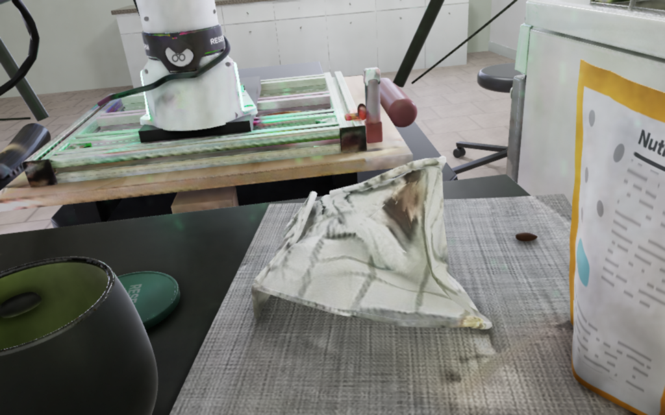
What is the depth value of the checked white cloth located at (x=348, y=266)? (in cm) Answer in a sentence.
As far as I can tell, the checked white cloth located at (x=348, y=266) is 37 centimeters from the camera.
What is the distance between the camera and pixel (x=213, y=131)? (in cm) Answer in a sentence.
The depth of pixel (x=213, y=131) is 79 centimeters.
Tell me the distance between the camera and pixel (x=514, y=345). (in cm) Answer in a sentence.
The camera sees pixel (x=514, y=345) at a depth of 36 centimeters.
Could you estimate how far pixel (x=502, y=240) is from the camera? (in cm) Answer in a sentence.
Pixel (x=502, y=240) is at a depth of 49 centimeters.
Let me know the depth of pixel (x=25, y=86). (in cm) Answer in a sentence.
Pixel (x=25, y=86) is at a depth of 105 centimeters.
For this photo, is pixel (x=35, y=397) or pixel (x=178, y=41) closer to the camera? Answer in a sentence.
Measured from the camera, the closer of pixel (x=35, y=397) and pixel (x=178, y=41) is pixel (x=35, y=397).
I want to know how far pixel (x=23, y=342) is from the camera. (in cm) Answer in a sentence.
Pixel (x=23, y=342) sits 32 centimeters from the camera.
Could you tell me how far apart pixel (x=514, y=345) and the checked white cloth located at (x=348, y=266) really are? (in cm) Answer in a sentence.
The distance from pixel (x=514, y=345) to the checked white cloth located at (x=348, y=266) is 13 centimeters.
